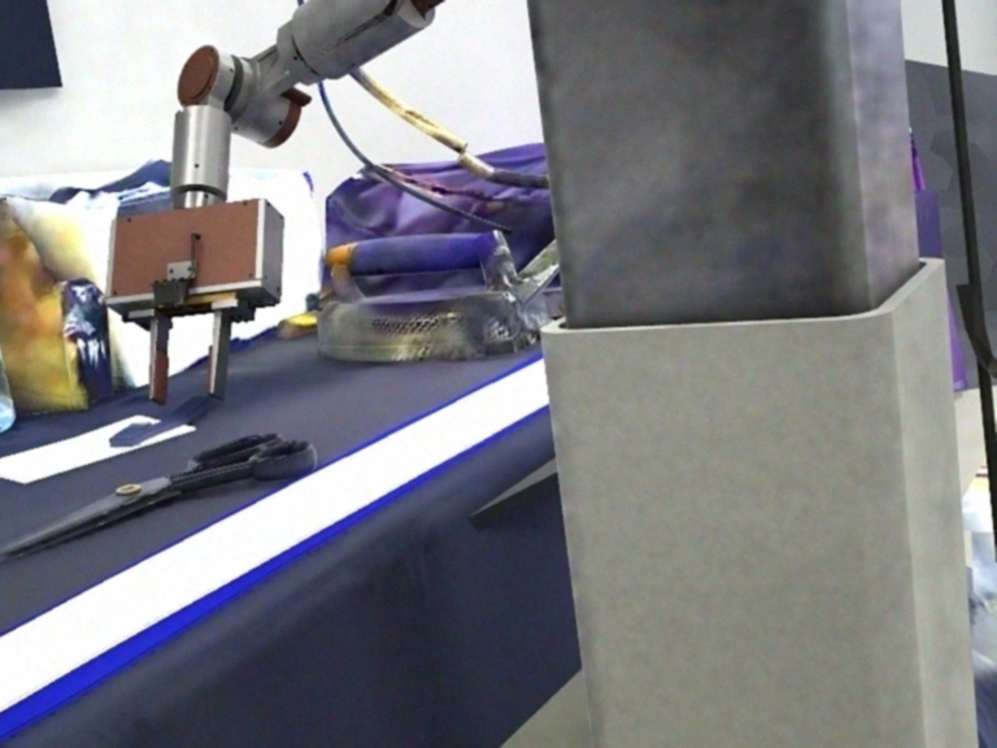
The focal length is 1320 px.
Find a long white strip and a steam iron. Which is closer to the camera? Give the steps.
Long white strip: pixel (303, 501), depth ≈ 78.3 cm
Steam iron: pixel (396, 318), depth ≈ 123.3 cm
Depths: 78.3 < 123.3
Answer: long white strip
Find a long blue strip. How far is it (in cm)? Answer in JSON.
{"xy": [16, 720], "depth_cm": 53.9}
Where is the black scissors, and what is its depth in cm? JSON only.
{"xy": [242, 460], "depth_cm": 89.0}
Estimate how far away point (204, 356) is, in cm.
140.1
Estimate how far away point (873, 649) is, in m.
0.51
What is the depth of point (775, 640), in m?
0.53
